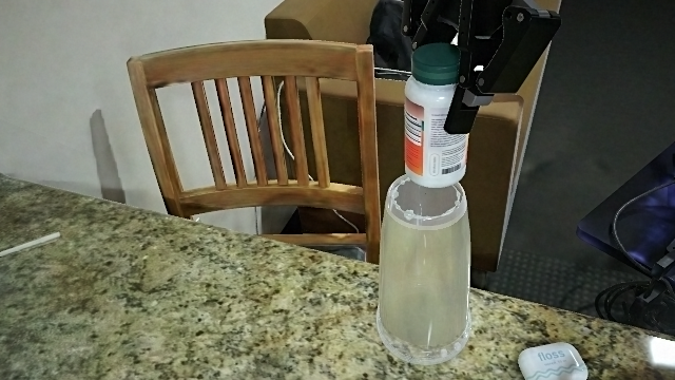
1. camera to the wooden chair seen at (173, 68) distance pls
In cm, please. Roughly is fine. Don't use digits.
One hundred four centimetres
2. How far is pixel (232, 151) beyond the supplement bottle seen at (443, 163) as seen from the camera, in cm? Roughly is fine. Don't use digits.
Seventy-two centimetres
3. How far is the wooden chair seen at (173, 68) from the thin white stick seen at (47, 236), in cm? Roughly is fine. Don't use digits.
Forty-two centimetres
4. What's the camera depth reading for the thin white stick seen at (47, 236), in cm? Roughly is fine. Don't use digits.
Seventy-six centimetres
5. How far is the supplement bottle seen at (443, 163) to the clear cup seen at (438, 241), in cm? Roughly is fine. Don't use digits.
Seven centimetres
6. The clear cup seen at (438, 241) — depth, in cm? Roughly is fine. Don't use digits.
Forty-six centimetres
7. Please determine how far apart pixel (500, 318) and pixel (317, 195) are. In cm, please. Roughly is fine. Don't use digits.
Sixty-four centimetres
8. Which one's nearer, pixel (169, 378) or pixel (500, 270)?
Pixel (169, 378)
